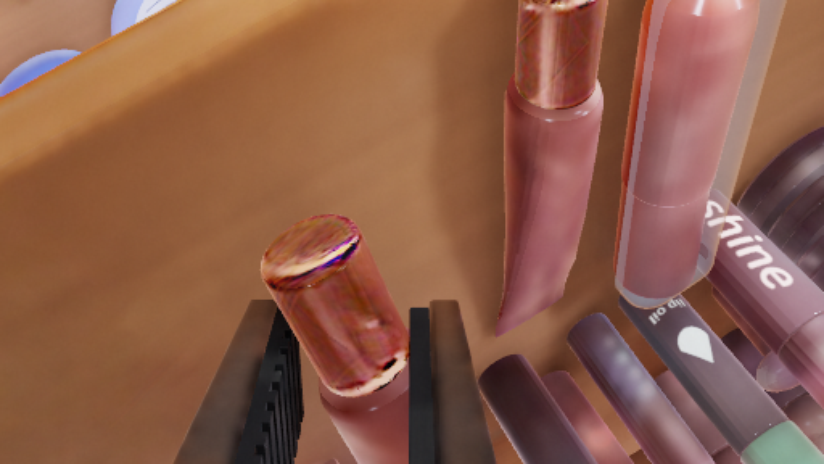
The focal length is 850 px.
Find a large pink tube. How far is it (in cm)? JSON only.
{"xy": [712, 120], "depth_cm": 17.5}
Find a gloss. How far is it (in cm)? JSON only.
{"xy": [615, 355], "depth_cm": 25.9}
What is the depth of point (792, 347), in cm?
21.7
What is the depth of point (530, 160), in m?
0.17
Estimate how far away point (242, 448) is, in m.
0.10
